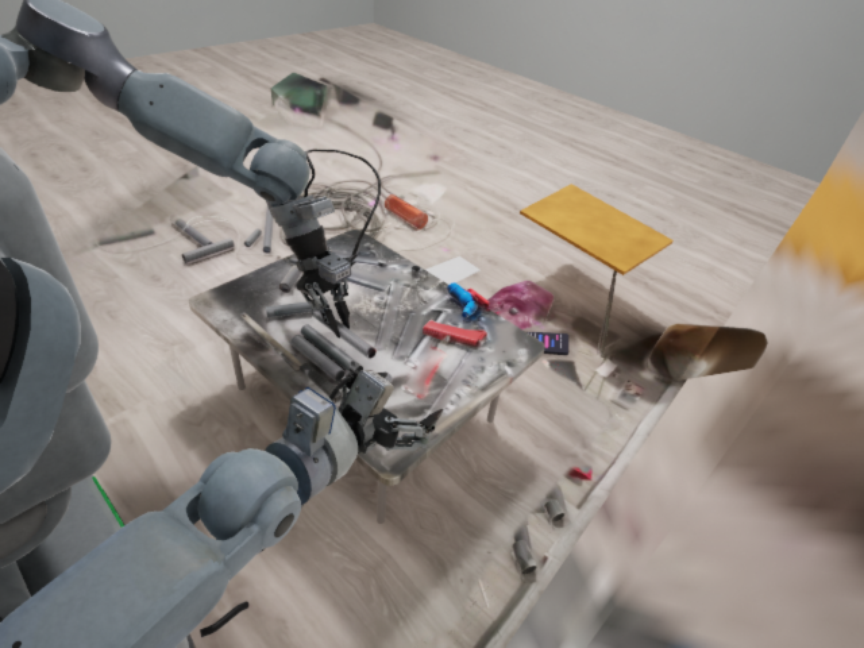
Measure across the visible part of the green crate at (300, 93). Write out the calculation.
True size ≈ 25.5 cm
Edges: (271, 93), (326, 106)
Apparent size = √((326 − 271)² + (106 − 93)²) = 57 px
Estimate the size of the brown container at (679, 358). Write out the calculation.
True size ≈ 30.3 cm
Edges: (652, 352), (765, 352)
Apparent size = 765 − 652 = 113 px
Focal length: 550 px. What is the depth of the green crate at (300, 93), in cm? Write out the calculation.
Depth = focal length × true size ÷ apparent size = 550 × 25.5 ÷ 57 = 246.1 cm
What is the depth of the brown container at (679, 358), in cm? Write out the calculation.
Depth = focal length × true size ÷ apparent size = 550 × 30.3 ÷ 113 = 147.5 cm
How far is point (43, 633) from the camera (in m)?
0.411
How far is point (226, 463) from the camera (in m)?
0.542
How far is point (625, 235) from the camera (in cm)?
143.1
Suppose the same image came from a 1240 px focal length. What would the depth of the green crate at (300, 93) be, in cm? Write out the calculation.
Depth = focal length × true size ÷ apparent size = 1240 × 25.5 ÷ 57 = 554.7 cm
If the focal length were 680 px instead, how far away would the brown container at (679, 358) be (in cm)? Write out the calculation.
Depth = focal length × true size ÷ apparent size = 680 × 30.3 ÷ 113 = 182.3 cm
